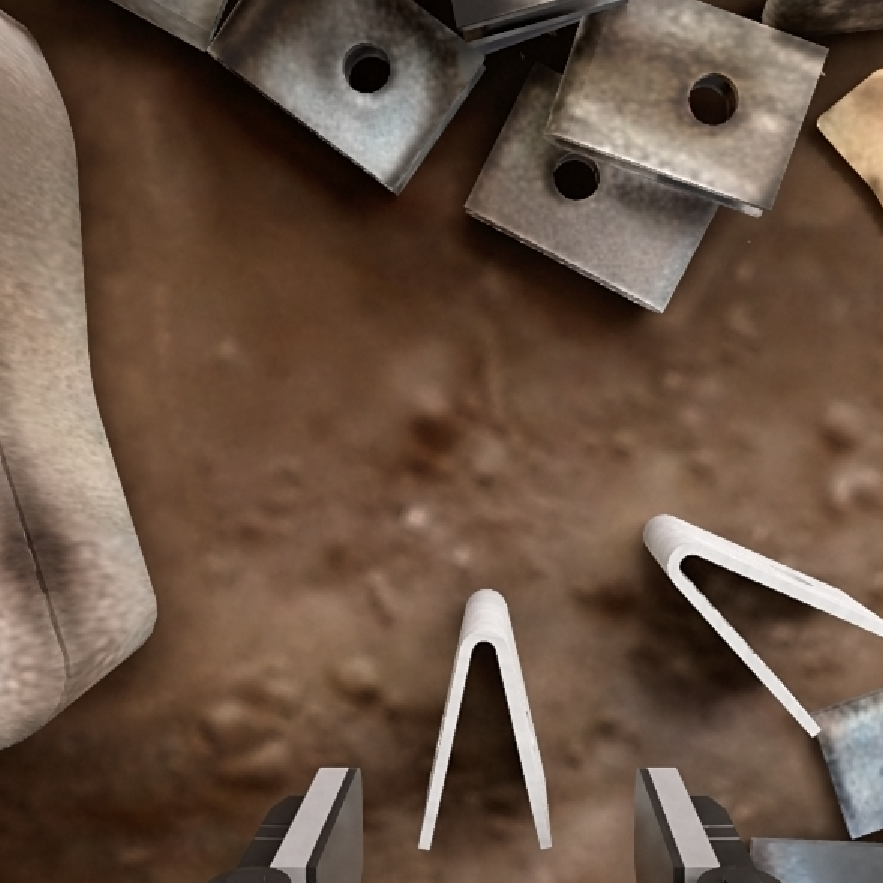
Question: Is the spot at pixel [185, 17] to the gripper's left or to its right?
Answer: Left

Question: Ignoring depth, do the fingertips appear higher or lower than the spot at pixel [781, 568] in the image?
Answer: Lower

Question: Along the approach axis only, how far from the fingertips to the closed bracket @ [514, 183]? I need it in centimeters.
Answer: ~2.1 centimeters

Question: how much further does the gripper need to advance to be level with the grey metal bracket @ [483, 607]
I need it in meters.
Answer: ~0.016 meters

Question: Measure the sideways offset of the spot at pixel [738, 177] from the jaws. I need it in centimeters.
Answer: 4.2 centimeters to the right

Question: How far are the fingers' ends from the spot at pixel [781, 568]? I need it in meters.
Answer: ~0.072 meters

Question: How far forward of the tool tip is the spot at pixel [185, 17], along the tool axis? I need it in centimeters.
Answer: ~1.9 centimeters

